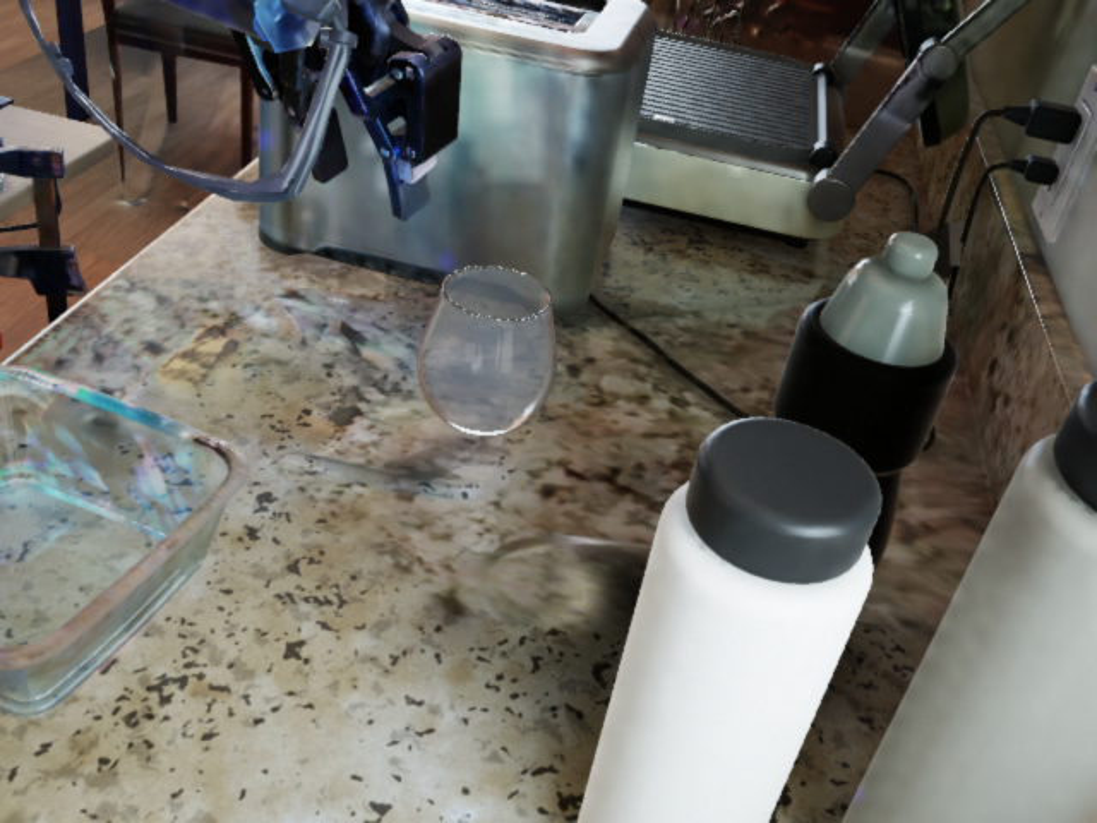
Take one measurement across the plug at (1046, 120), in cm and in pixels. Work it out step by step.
Real size ≈ 5.0 cm
Edge pixels: (1004, 112), (1079, 127)
Size in the image = sqrt((1079 - 1004)^2 + (127 - 112)^2) = 76 px
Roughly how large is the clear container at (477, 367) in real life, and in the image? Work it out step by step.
Real size ≈ 10.7 cm
Edge pixels: (486, 266), (486, 437)
Size in the image = 437 - 266 = 171 px
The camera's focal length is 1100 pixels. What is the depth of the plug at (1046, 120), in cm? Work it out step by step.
Distance = focal length * real size / size in the image = 1100 * 5.0 / 76 = 72.4 cm
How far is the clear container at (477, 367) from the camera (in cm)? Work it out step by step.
Distance = focal length * real size / size in the image = 1100 * 10.7 / 171 = 68.8 cm
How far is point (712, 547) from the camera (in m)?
0.333
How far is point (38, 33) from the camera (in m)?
0.540
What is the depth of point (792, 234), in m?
0.955
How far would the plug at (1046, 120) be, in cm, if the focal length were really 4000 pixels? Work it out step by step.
Distance = focal length * real size / size in the image = 4000 * 5.0 / 76 = 263.2 cm
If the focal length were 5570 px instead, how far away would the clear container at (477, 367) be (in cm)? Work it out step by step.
Distance = focal length * real size / size in the image = 5570 * 10.7 / 171 = 348.5 cm
